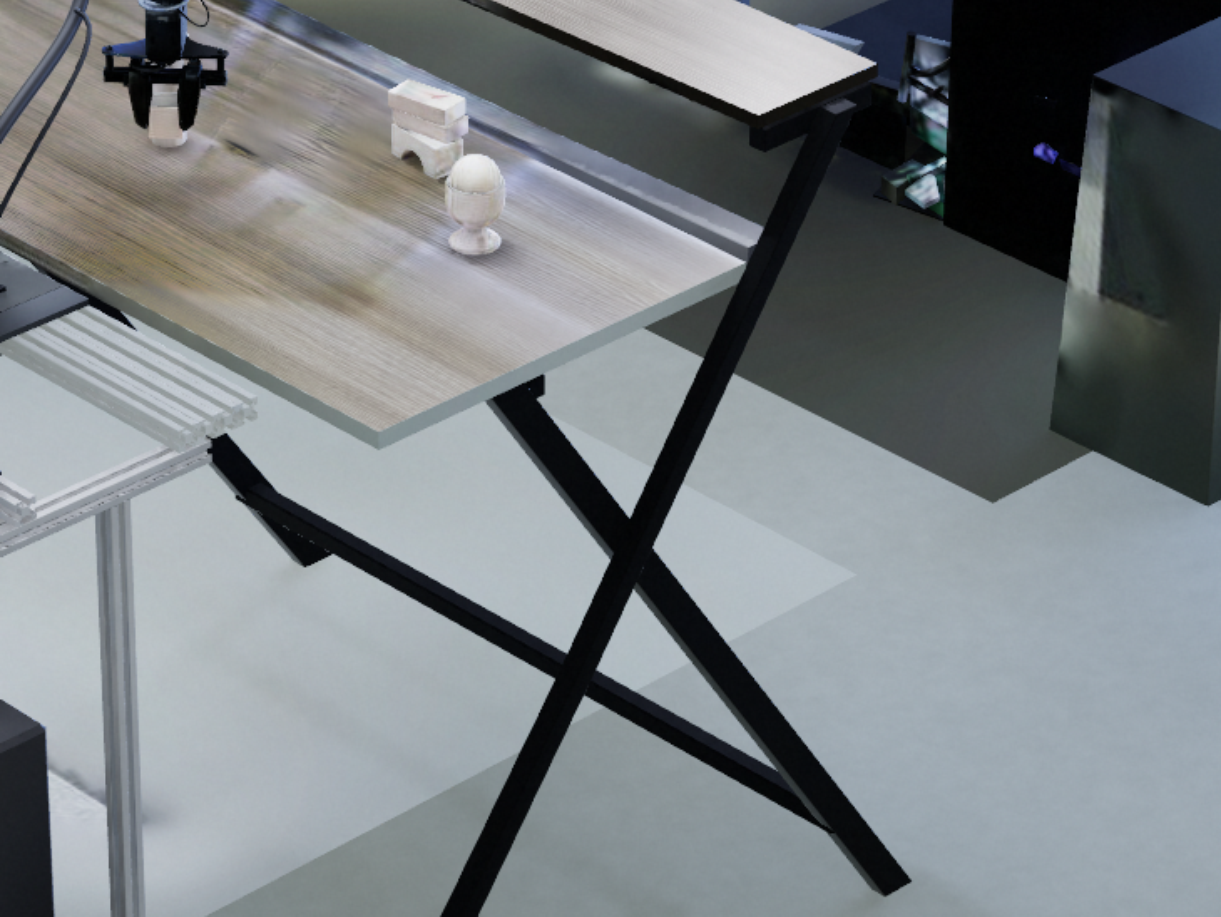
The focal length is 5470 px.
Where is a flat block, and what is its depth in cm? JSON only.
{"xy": [435, 104], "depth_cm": 452.9}
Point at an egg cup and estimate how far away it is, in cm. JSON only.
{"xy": [479, 236], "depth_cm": 443.0}
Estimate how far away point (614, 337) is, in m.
4.341
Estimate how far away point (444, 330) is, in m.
4.315
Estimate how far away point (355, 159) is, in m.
4.569
